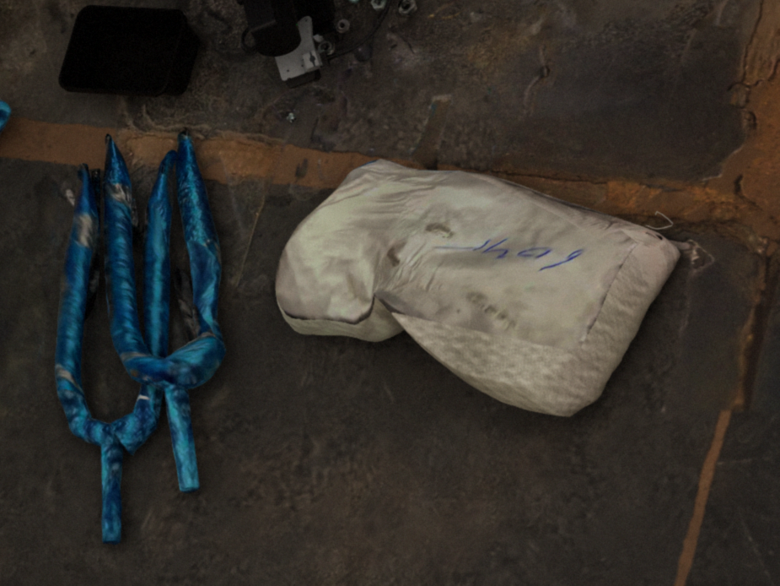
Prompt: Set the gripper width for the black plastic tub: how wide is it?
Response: roughly 0.2 m

